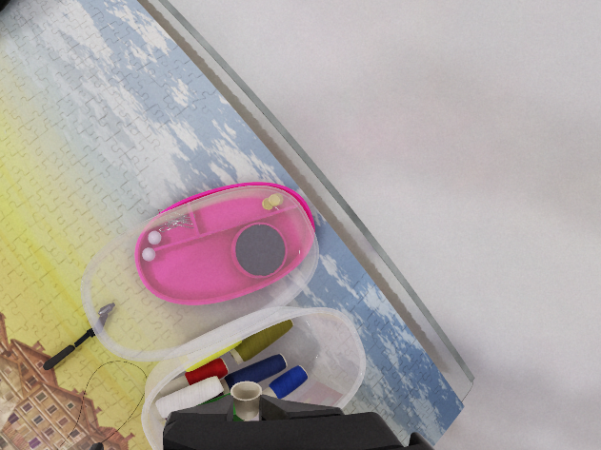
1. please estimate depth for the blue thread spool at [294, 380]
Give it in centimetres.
28.5 centimetres
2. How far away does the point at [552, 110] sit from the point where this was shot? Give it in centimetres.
15.5 centimetres
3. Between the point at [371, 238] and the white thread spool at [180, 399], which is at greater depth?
the point at [371, 238]
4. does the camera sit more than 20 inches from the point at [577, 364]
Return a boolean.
false
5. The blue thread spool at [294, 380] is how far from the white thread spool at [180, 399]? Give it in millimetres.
87 millimetres
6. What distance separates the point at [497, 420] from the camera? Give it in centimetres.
40.5 centimetres
